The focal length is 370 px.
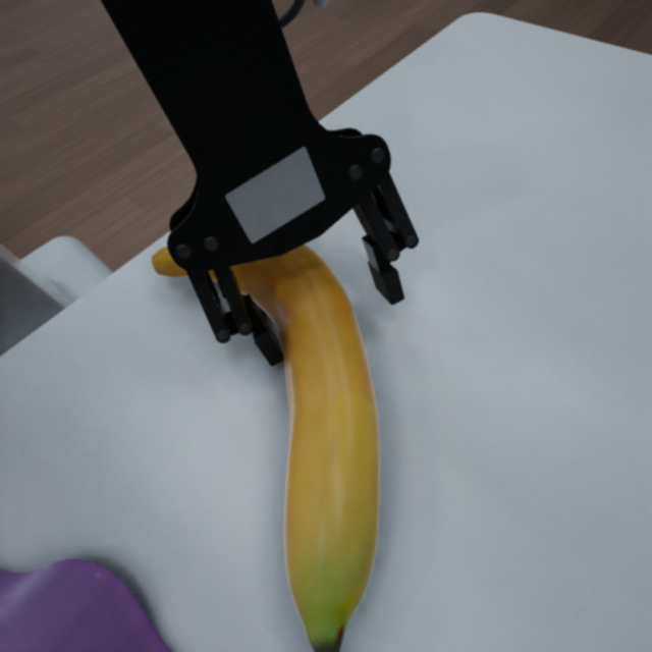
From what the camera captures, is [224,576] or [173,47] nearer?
[173,47]

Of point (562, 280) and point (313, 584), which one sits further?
point (562, 280)

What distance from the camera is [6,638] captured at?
0.117 metres

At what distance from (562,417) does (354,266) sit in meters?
0.131

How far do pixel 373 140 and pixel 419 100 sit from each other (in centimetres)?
21.4

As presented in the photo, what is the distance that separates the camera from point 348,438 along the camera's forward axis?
0.133 meters

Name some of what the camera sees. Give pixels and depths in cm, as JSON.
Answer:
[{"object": "yellow banana", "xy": [325, 580], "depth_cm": 11.7}]

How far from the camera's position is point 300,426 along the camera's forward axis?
0.465ft

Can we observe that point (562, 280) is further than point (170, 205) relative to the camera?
No

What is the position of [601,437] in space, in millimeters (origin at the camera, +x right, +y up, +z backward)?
(123, -50, -165)

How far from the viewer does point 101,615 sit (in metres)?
0.131

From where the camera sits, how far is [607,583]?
140mm

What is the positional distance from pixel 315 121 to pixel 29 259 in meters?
0.987

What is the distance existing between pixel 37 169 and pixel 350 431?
6.336 feet

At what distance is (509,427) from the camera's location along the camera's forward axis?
0.170 metres

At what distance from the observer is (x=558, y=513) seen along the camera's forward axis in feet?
0.498

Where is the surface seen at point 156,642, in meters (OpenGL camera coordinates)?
(-0.063, -0.117, -0.136)

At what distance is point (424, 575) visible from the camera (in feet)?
0.473
